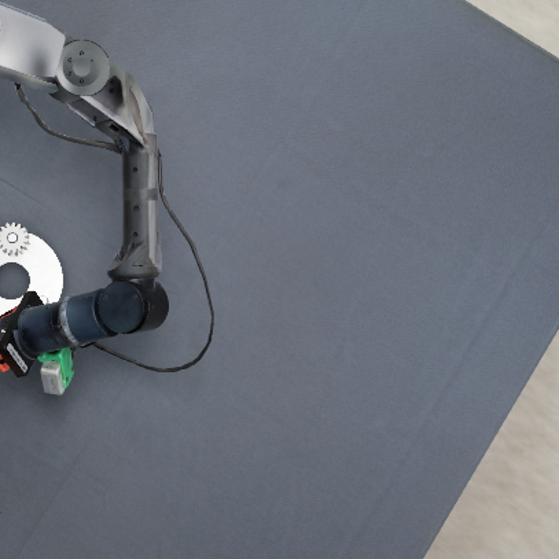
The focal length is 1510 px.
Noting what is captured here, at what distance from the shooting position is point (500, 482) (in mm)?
2907

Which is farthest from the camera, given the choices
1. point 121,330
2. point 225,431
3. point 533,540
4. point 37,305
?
point 533,540

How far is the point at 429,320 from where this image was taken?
2.037 meters

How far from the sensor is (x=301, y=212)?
6.721 feet

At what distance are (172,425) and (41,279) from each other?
260 millimetres

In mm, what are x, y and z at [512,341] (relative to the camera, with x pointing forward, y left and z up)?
(2040, -312, -83)

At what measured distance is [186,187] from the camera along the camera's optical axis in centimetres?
204.3

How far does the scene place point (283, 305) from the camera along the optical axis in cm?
202.7

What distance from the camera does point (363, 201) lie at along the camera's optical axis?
205.7cm

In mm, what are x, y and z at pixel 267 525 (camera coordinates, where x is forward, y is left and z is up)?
(1979, 16, -321)

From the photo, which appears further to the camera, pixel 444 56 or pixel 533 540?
pixel 533 540

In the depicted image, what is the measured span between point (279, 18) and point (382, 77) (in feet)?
0.539

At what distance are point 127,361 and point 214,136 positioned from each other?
1.081ft

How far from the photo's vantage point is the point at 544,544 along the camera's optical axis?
289.4 cm

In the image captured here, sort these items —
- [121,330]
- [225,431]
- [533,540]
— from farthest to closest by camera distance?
[533,540] > [225,431] > [121,330]

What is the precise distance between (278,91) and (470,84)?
0.872 ft

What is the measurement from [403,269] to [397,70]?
0.913 ft

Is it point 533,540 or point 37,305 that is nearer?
point 37,305

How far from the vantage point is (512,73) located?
2.099m

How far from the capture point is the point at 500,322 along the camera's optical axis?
80.42 inches

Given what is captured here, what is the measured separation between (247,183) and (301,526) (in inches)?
18.26

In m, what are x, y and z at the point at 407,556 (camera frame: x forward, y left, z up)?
(1.985, -0.166, -0.362)
